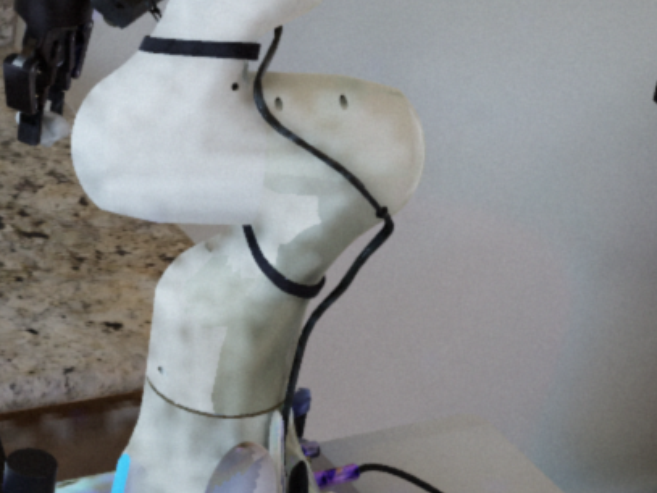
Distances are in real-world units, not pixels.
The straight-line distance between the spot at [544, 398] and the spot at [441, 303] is 0.27 metres.
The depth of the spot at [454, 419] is 2.36 metres.
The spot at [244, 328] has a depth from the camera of 1.92 metres.
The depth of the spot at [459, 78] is 3.28 metres.
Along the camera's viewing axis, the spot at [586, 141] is 3.44 metres out.
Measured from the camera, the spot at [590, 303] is 3.60 metres away.
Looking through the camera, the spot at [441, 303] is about 3.46 metres away.
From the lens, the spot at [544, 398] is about 3.64 metres away.
